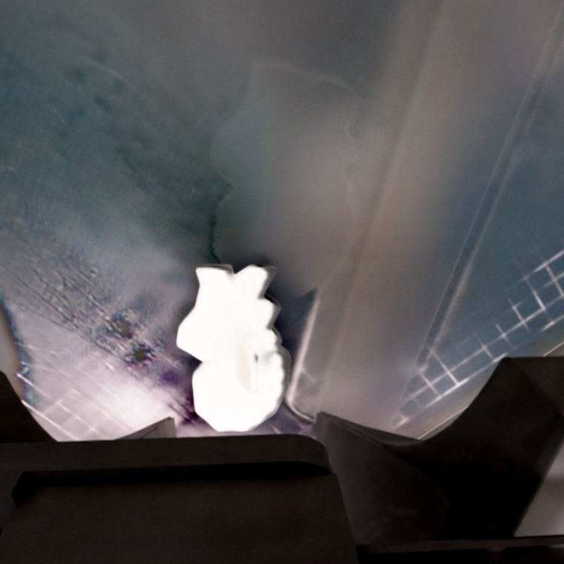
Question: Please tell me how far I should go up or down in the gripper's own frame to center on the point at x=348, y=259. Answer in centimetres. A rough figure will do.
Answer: 6 centimeters up

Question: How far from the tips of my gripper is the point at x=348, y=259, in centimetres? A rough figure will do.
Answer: approximately 8 centimeters

